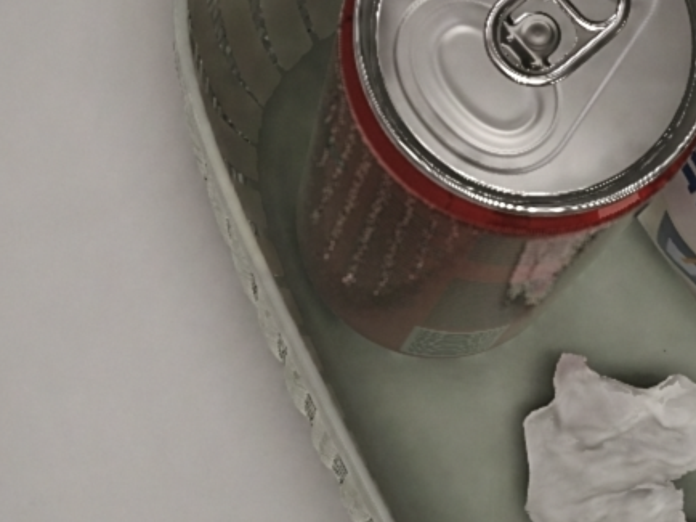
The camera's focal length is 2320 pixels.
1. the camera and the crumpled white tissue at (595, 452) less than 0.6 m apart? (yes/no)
Yes.
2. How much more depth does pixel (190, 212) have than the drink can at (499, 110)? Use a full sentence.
Pixel (190, 212) sits deeper in the scene than the drink can at (499, 110), by 0.143 m.
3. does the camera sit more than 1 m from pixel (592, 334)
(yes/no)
No.
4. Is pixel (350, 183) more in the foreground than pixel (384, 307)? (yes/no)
Yes.
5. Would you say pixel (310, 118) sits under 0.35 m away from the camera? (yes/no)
No.
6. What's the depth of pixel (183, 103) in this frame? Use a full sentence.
In this image, the depth of pixel (183, 103) is roughly 0.478 m.
